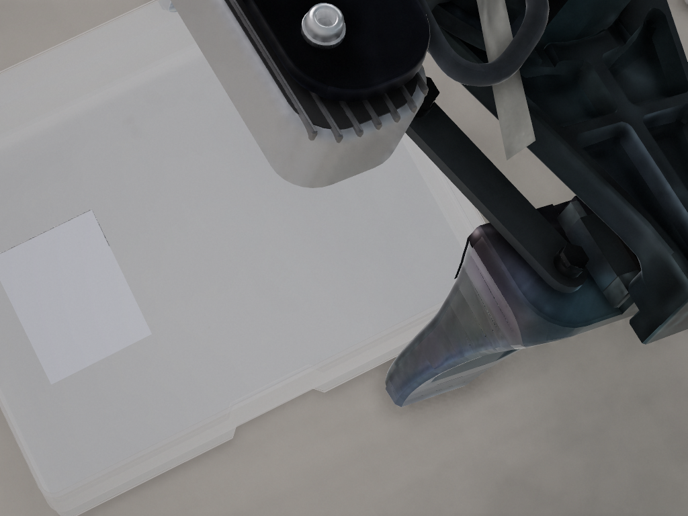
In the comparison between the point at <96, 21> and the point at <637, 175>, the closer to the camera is the point at <637, 175>.
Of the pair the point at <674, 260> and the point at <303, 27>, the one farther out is the point at <674, 260>.
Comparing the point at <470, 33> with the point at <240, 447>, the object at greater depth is the point at <240, 447>.
